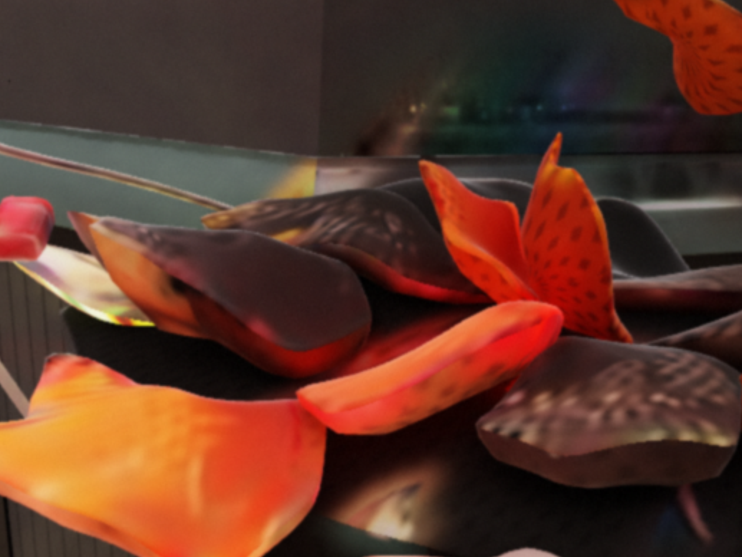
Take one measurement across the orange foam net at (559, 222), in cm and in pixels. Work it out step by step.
Physical size ≈ 8.9 cm
Edge pixels: (544, 157), (586, 334)
Apparent size = √((586 - 544)² + (334 - 157)²) = 182 px
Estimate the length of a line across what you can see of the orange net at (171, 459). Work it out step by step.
Physical size ≈ 11.7 cm
Edge pixels: (34, 392), (299, 522)
Apparent size = √((299 - 34)² + (522 - 392)²) = 295 px
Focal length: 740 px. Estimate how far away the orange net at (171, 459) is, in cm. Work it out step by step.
Distance from the camera = focal length · physical size / apparent size = 740 · 11.7 / 295 = 29.3 cm
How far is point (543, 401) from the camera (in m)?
0.29
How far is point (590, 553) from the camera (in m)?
0.26
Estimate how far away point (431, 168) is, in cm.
40.2
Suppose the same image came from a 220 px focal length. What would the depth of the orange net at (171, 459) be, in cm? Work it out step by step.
Distance from the camera = focal length · physical size / apparent size = 220 · 11.7 / 295 = 8.7 cm
